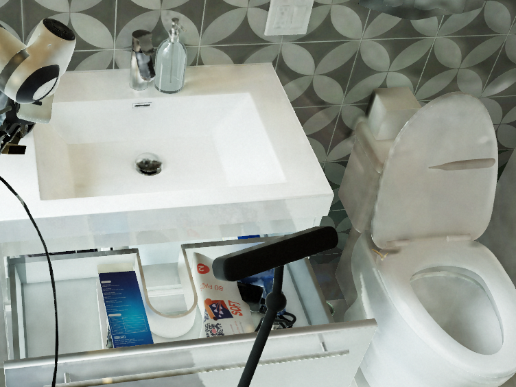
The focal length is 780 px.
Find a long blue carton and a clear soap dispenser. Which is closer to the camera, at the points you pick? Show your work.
Long blue carton: at (134, 318), depth ≈ 170.4 cm
Clear soap dispenser: at (168, 53), depth ≈ 189.2 cm
Comparison: 170.4 < 189.2
Closer: long blue carton
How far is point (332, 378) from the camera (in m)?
1.703
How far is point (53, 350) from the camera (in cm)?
170.4
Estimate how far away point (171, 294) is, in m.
1.899
